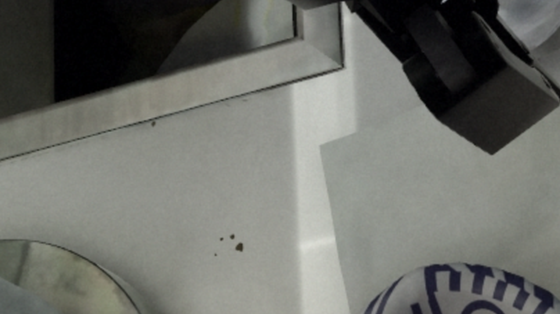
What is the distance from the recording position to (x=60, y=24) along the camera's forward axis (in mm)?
1584

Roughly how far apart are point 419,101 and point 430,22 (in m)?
0.21

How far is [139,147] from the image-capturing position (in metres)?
1.17

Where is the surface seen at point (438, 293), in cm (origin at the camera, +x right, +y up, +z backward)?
(5.2, -4.5, -103.2)

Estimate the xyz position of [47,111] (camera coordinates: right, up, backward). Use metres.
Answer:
(-0.088, 0.017, -1.192)

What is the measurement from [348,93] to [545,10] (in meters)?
0.09

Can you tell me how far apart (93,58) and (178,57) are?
0.18 m

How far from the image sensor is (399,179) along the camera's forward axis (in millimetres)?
1104

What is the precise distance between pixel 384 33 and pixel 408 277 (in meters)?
0.13

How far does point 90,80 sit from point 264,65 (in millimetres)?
435

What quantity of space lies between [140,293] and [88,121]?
7.8 cm

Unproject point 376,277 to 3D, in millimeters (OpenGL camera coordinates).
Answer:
(34, -42, -1093)

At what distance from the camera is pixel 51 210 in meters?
1.18

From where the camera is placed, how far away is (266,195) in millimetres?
1131

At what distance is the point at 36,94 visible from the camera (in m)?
1.28

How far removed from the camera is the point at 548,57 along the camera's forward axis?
3.582 ft

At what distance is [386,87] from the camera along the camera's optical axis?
3.684ft

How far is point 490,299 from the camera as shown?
40.41 inches
